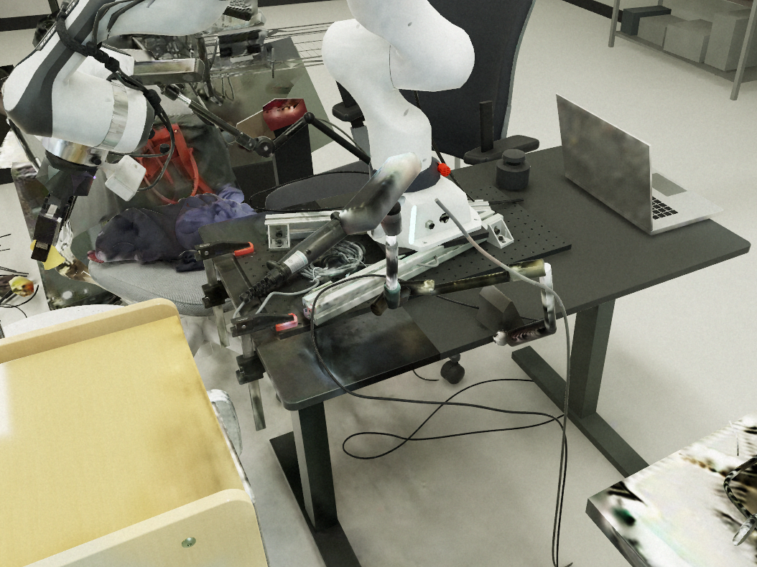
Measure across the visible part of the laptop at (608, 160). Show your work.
Real span ~ 36.9 cm
Edge pixels: (559, 126), (696, 221)
Span in the image = sqrt((696 - 559)**2 + (221 - 126)**2) = 167 px
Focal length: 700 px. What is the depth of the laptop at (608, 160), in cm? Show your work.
Depth = focal length * real span / span in the image = 700 * 36.9 / 167 = 154.7 cm
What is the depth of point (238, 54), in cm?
225.0
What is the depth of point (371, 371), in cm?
110.7
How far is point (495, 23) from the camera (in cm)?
198.5
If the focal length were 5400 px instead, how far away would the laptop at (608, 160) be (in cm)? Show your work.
Depth = focal length * real span / span in the image = 5400 * 36.9 / 167 = 1193.2 cm
